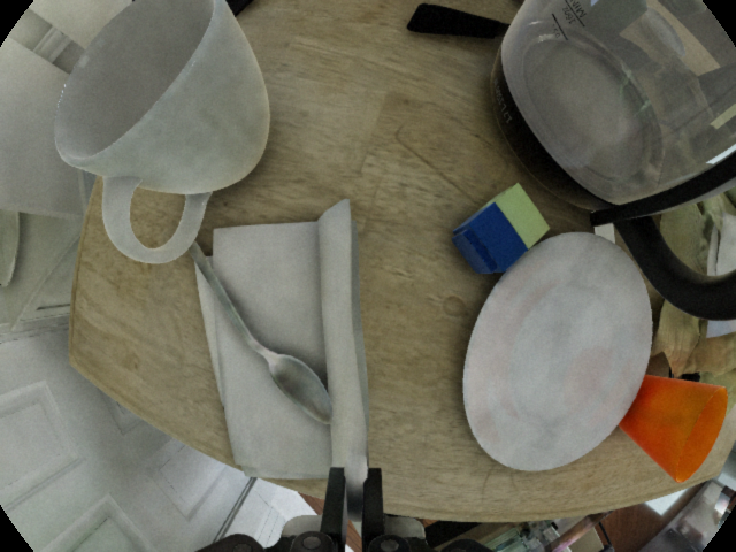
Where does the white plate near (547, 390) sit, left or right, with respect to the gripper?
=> right
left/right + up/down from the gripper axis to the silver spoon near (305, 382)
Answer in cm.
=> left by 3.4, up by 1.9
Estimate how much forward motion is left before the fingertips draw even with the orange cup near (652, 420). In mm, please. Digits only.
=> 28
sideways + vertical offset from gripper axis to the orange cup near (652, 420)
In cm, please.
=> right by 21.6, down by 2.2
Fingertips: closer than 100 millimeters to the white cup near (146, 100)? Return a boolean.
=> False
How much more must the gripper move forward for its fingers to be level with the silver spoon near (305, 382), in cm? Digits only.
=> 7.2
